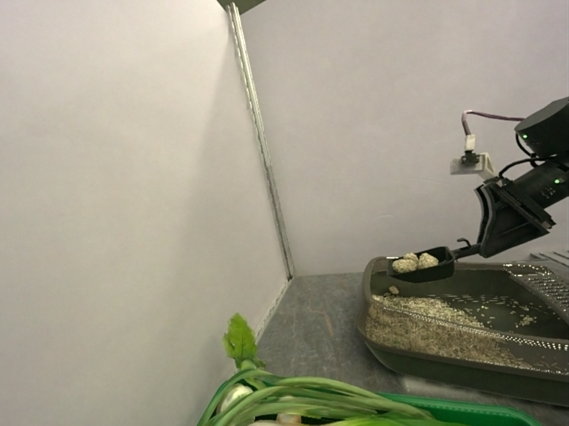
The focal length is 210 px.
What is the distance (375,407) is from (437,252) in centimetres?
32.0

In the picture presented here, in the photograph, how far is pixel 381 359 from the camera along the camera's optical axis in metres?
0.34

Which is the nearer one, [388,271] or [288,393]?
[288,393]

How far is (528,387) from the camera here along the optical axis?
25.6 cm

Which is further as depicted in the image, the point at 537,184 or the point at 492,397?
the point at 537,184

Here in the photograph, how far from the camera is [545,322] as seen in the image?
375 mm

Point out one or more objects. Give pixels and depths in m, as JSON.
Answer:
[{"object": "green long beans", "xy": [367, 407], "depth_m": 0.235}, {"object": "green leaf sprig", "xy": [242, 356], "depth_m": 0.334}, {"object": "black litter scoop", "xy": [444, 251], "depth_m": 0.419}]

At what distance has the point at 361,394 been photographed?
249mm

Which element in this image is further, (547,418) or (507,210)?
(507,210)

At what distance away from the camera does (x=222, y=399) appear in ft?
0.92

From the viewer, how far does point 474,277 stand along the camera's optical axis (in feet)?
1.54

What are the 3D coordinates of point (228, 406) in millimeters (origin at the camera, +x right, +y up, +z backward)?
(-70, -243, -265)

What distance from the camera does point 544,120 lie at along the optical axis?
28.7cm

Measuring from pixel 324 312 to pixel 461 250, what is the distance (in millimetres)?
327

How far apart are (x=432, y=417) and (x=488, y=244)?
0.27 m

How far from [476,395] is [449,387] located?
0.096 ft

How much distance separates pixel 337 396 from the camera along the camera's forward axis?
9.68 inches

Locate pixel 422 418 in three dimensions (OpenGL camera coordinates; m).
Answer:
(0.141, -0.211, -0.216)
